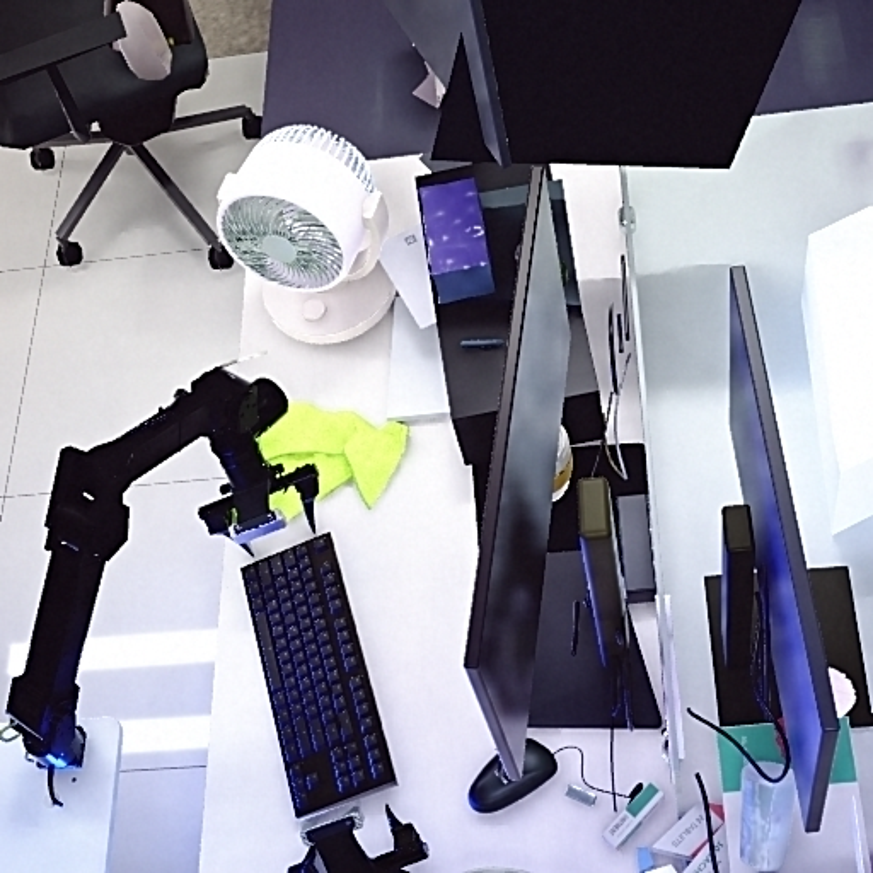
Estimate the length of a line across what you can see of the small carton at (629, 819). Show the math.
Real size: about 8.6 cm
Edge pixels: (608, 843), (658, 789)
Apparent size = sqrt((658 - 608)^2 + (843 - 789)^2) = 74 px
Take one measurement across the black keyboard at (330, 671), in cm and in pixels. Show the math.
Real size: about 13.6 cm
Edge pixels: (267, 688), (366, 662)
Apparent size = sqrt((366 - 267)^2 + (688 - 662)^2) = 102 px
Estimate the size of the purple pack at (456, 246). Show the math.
Real size: about 16.4 cm
Edge pixels: (446, 184), (466, 298)
Apparent size = sqrt((466 - 446)^2 + (298 - 184)^2) = 116 px
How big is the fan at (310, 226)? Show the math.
Real size: about 31.2 cm
Edge pixels: (257, 144), (373, 324)
Apparent size = sqrt((373 - 257)^2 + (324 - 144)^2) = 214 px
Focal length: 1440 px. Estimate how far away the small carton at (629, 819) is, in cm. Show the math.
Distance from the camera = focal length * real size / apparent size = 1440 * 8.6 / 74 = 167.4 cm
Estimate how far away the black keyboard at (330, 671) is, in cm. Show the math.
Distance from the camera = focal length * real size / apparent size = 1440 * 13.6 / 102 = 192.0 cm
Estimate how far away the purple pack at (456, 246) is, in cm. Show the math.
Distance from the camera = focal length * real size / apparent size = 1440 * 16.4 / 116 = 203.6 cm
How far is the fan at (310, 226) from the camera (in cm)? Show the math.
Distance from the camera = focal length * real size / apparent size = 1440 * 31.2 / 214 = 209.9 cm
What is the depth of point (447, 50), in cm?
187.4
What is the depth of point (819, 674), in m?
1.25
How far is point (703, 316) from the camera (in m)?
2.05
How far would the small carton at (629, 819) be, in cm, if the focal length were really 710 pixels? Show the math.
Distance from the camera = focal length * real size / apparent size = 710 * 8.6 / 74 = 82.5 cm
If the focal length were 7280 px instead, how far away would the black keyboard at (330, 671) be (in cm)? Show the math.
Distance from the camera = focal length * real size / apparent size = 7280 * 13.6 / 102 = 970.7 cm
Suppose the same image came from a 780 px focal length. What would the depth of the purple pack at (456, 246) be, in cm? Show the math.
Distance from the camera = focal length * real size / apparent size = 780 * 16.4 / 116 = 110.3 cm
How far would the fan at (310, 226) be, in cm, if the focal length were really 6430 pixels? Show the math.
Distance from the camera = focal length * real size / apparent size = 6430 * 31.2 / 214 = 937.5 cm
